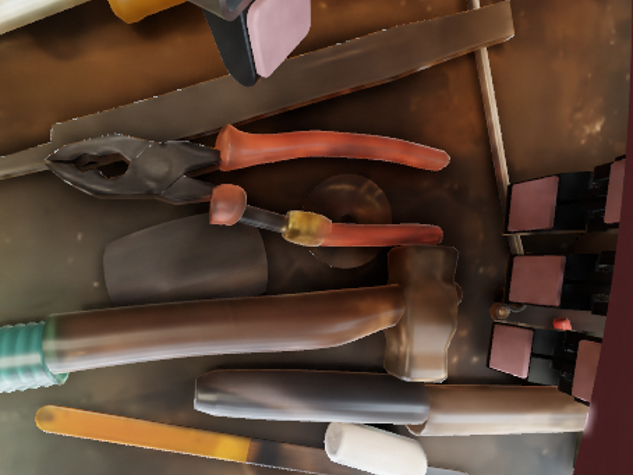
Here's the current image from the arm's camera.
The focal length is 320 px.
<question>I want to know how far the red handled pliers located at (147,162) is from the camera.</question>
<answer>Measured from the camera, the red handled pliers located at (147,162) is 151 millimeters away.</answer>
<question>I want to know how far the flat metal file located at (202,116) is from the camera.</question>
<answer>Measured from the camera, the flat metal file located at (202,116) is 172 millimeters away.</answer>
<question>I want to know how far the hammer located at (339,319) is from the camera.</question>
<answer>Measured from the camera, the hammer located at (339,319) is 165 millimeters away.</answer>
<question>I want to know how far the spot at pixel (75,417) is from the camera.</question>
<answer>Measured from the camera, the spot at pixel (75,417) is 137 millimeters away.</answer>
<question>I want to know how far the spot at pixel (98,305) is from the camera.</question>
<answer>Measured from the camera, the spot at pixel (98,305) is 150 millimeters away.</answer>
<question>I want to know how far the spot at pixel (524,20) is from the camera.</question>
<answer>Measured from the camera, the spot at pixel (524,20) is 249 millimeters away.</answer>
